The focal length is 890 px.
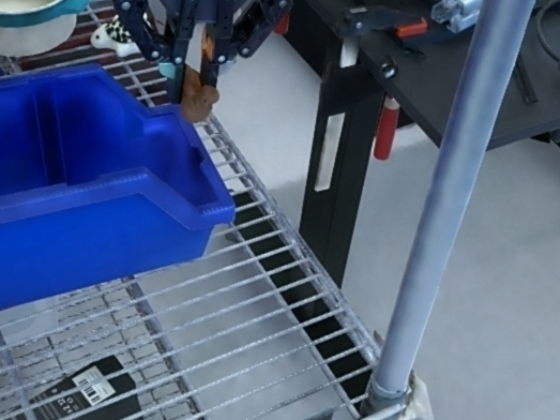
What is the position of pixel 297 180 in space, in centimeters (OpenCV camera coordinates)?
(3.8, -6.2, 188.0)

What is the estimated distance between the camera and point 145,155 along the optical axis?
81.4 cm

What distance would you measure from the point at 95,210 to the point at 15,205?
65 mm

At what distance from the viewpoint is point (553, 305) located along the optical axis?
5.579ft

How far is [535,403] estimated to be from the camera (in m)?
1.547

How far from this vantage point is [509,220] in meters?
1.850

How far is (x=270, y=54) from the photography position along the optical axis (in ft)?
7.127

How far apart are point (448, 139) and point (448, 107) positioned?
40.7 centimetres

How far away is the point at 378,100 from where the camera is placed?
1191mm

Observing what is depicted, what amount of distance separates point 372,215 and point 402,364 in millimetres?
1177

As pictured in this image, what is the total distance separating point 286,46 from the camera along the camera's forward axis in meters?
2.199

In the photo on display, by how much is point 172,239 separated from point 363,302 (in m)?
0.974

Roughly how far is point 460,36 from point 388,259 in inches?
31.96

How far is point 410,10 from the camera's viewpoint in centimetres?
99.8

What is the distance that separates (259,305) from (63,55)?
686mm

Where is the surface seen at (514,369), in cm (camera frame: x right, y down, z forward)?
(42.3, 28.6, 159.3)

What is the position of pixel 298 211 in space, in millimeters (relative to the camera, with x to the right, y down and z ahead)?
(39, 3, 1819)

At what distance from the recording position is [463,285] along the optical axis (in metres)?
1.718
